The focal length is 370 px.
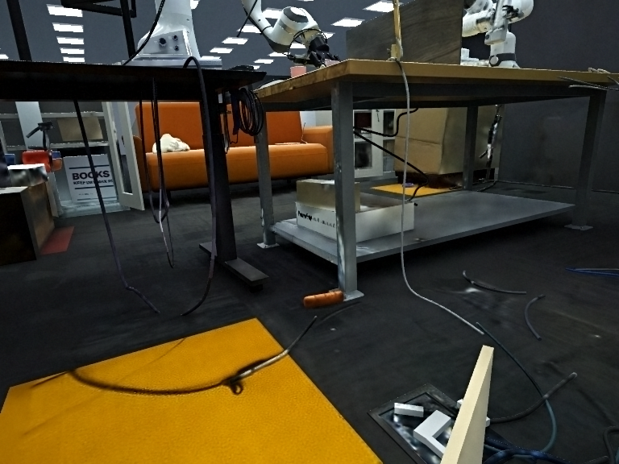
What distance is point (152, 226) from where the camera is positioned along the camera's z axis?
2.362 m

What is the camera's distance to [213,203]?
1060 millimetres

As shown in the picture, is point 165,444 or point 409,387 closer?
point 165,444

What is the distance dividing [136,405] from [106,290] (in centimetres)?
74.1

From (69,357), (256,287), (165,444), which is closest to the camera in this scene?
(165,444)

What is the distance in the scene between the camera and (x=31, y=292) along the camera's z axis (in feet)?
4.607

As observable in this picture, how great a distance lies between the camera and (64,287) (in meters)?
1.444

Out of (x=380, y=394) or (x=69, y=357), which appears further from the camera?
(x=69, y=357)

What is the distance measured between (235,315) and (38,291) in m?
0.841

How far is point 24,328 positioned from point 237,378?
0.761m

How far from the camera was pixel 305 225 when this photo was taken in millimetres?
1697

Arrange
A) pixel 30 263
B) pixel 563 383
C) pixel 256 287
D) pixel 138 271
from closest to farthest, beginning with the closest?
pixel 563 383, pixel 256 287, pixel 138 271, pixel 30 263

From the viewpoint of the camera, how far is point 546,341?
37.25 inches

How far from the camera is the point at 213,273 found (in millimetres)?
1515

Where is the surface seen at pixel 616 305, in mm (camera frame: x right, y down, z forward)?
(909, 218, 1108)

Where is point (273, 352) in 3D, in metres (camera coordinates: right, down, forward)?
(-0.091, 0.306, 0.950)

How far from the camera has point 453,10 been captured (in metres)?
1.306

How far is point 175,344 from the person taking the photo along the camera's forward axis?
39.68 inches

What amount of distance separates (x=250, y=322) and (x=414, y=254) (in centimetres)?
84.4

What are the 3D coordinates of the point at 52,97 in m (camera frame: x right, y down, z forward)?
(-0.739, -0.389, 1.076)

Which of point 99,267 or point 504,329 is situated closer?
point 504,329

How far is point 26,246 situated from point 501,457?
203.4 cm

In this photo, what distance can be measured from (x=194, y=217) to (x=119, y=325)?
152.6 cm
